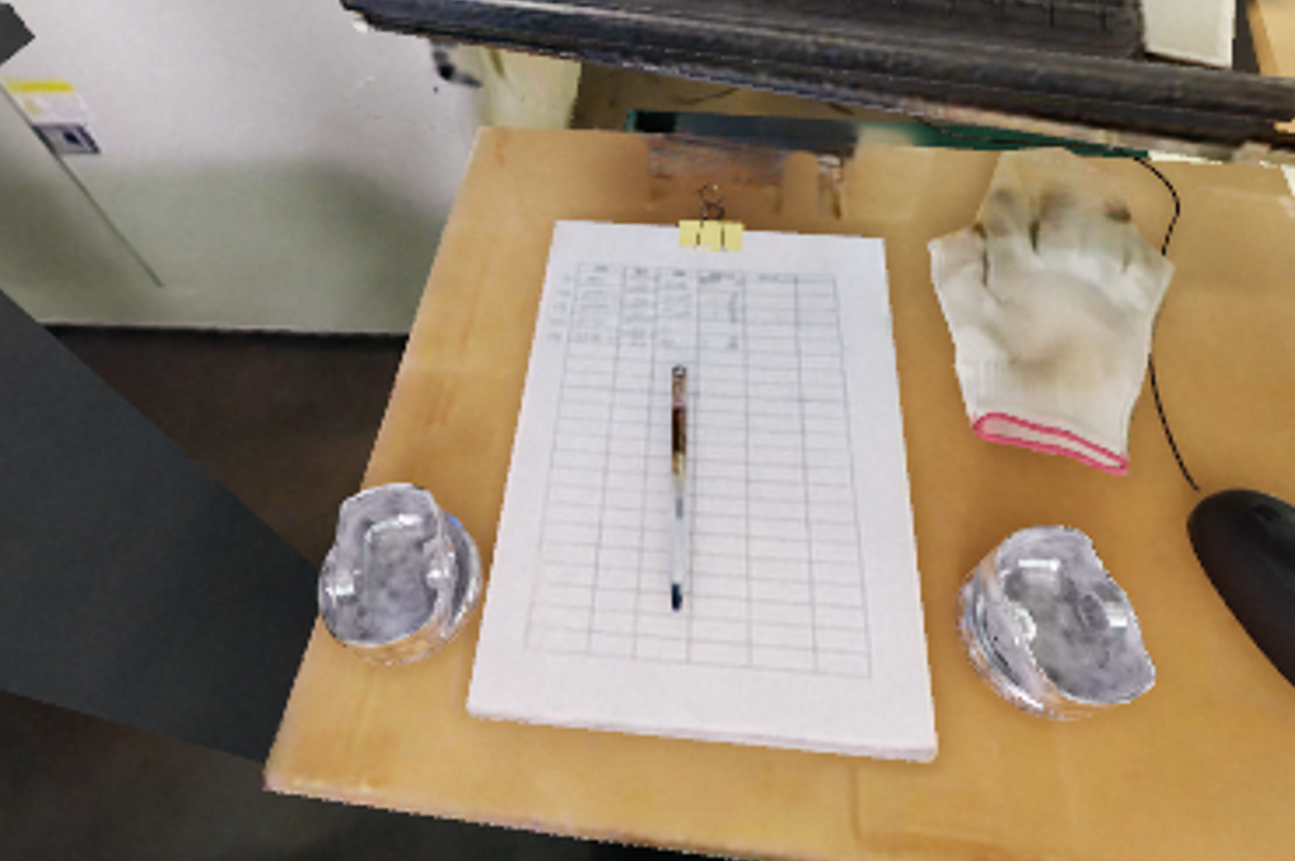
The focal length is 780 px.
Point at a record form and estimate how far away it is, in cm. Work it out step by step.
Location: (771, 551)
Edges: (511, 458), (909, 497)
Size in pixels = sqrt((909 - 511)**2 + (497 - 458)**2) = 400 px
True size ~ 21.3 cm
Distance = focal length * true size / size in pixels = 780 * 21.3 / 400 = 41.5 cm
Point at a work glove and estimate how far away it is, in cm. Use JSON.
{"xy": [1037, 257], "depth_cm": 46.9}
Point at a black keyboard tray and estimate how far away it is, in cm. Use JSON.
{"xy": [719, 50], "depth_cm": 31.0}
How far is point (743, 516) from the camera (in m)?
0.406
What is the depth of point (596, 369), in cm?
45.9
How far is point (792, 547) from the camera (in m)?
0.396
